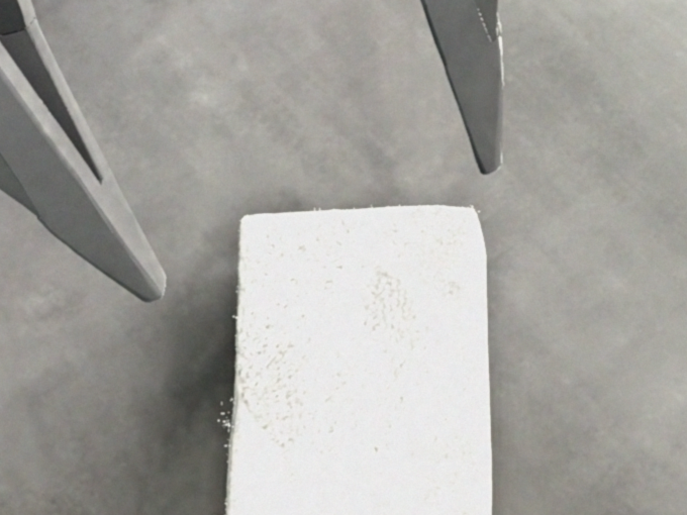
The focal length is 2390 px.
Compute the depth of the point at 646,460 in camera coordinates.

Somewhere near 0.567 m.

What depth does the camera see the white sponge at 401,423 at?

I'd say 0.547 m.

The point at 620,332 and the point at 466,2: which of them is farther from the lens?

The point at 620,332, by depth.

What depth does the camera see the point at 127,142 at?

0.624 m from the camera.

What depth does the camera see the point at 284,65 at?

The camera is 0.628 m from the point at 284,65.

